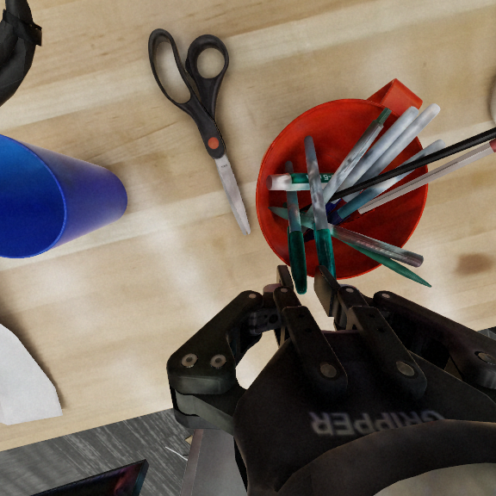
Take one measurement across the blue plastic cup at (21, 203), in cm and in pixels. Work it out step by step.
Actual size ≈ 8.2 cm
Endpoints: (4, 257), (39, 147)
Size in pixels = √((39 − 4)² + (257 − 147)²) = 115 px
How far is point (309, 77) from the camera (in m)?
0.215
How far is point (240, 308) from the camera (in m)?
0.104
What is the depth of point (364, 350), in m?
0.084
